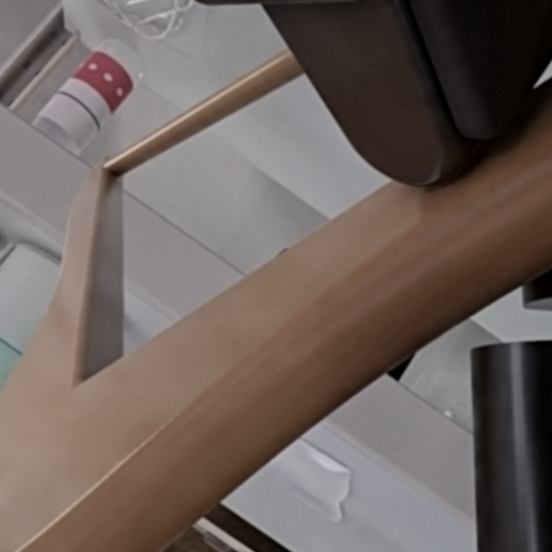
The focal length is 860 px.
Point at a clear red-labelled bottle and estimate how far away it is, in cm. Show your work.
Location: (94, 104)
Edge pixels: (70, 77), (112, 113)
Apparent span = √((112 - 70)² + (113 - 77)²) = 55 px
Real span ≈ 7.0 cm
Depth = focal length · real span / apparent span = 860 · 7.0 / 55 = 109.5 cm
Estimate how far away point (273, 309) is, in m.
0.095
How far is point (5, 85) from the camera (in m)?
1.188
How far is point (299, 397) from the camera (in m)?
0.091
